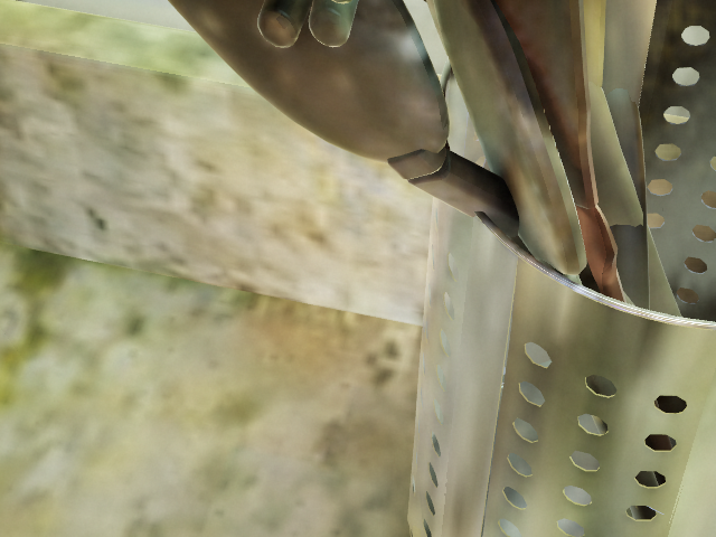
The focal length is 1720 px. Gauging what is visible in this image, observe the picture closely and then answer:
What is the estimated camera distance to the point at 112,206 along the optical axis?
1.847ft

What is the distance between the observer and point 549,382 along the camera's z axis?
15.20 inches

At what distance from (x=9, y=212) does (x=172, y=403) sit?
0.290ft

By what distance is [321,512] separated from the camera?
1.738ft

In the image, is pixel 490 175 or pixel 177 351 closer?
pixel 490 175

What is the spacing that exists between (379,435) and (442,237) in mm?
159

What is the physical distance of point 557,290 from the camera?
1.190 ft

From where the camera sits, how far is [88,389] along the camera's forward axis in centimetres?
55.6

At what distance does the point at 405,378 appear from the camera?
0.562m

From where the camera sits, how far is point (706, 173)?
0.485m

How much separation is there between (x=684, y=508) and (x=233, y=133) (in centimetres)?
19.0

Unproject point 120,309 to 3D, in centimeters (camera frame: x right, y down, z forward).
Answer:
(-8.0, 1.4, 57.7)

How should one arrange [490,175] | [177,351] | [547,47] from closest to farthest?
1. [547,47]
2. [490,175]
3. [177,351]

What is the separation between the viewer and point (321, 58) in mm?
337

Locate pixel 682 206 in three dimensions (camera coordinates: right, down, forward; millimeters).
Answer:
(94, -18, 498)

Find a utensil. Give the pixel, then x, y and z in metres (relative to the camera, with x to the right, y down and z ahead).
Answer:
(518, 115), at (0.031, -0.029, 0.331)

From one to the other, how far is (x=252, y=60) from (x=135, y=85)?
173 millimetres

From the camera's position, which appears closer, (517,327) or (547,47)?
(547,47)
